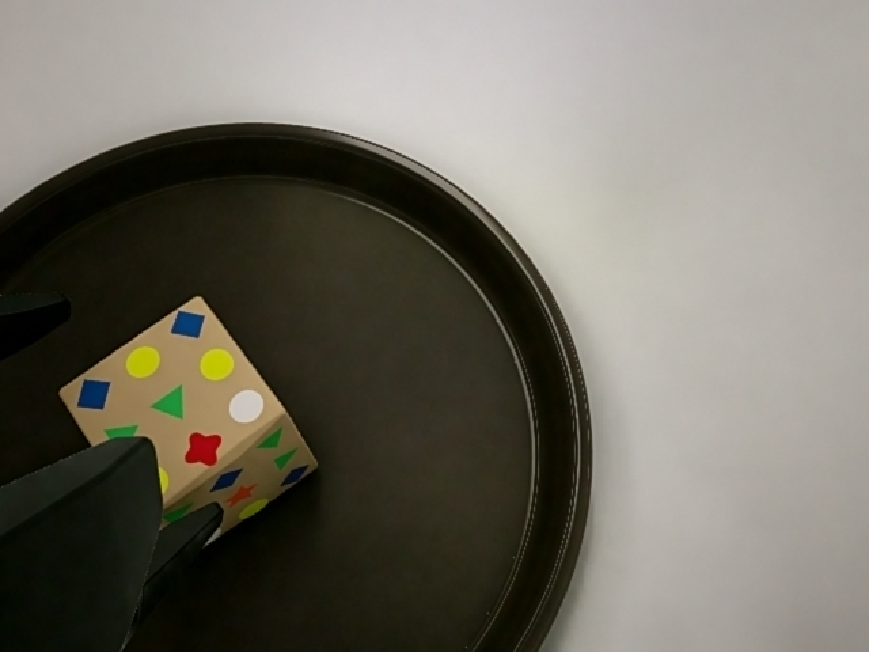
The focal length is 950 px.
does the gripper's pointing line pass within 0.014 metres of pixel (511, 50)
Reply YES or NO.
NO
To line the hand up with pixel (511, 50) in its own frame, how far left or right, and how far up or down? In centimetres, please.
right 1.4 centimetres; up 2.2 centimetres
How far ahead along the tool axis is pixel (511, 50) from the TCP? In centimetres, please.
~35.1 centimetres
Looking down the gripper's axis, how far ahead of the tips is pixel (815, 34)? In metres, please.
~0.355 metres
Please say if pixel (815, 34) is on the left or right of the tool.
right
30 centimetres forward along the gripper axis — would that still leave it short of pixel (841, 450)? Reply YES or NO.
NO
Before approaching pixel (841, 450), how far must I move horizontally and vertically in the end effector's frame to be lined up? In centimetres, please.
right 13.4 centimetres; down 11.2 centimetres
